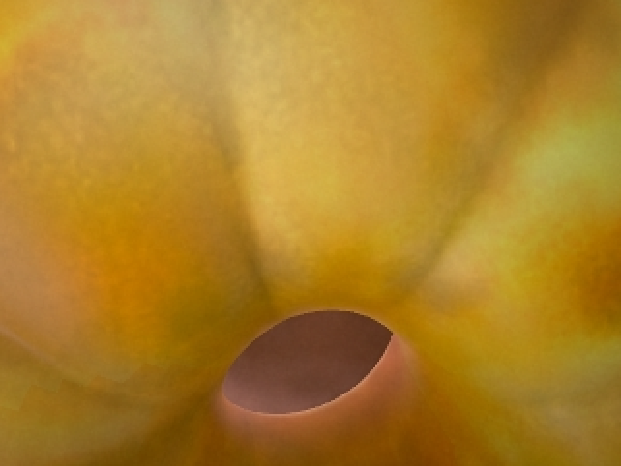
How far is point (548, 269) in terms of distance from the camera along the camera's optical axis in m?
0.060

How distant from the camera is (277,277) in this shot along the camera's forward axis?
0.198ft

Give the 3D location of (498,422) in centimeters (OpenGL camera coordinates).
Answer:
(1.3, -1.3, -6.9)

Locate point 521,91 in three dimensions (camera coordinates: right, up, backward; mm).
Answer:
(12, 8, -58)

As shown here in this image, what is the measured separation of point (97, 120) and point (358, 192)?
0.60 inches

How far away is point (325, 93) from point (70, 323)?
20 mm

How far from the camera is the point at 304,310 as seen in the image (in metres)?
0.067

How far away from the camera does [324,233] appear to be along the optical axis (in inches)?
2.27

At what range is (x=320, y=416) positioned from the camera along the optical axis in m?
0.098

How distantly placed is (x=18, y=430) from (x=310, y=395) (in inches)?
3.16

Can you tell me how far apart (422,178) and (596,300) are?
14 mm

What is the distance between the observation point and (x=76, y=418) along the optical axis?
0.195ft

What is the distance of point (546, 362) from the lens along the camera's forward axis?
0.063 m

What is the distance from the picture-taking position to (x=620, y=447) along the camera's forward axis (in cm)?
6.5

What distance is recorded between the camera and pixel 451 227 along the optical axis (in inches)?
2.35

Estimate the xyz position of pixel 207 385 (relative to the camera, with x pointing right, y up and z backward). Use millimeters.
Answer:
(-7, -11, -68)
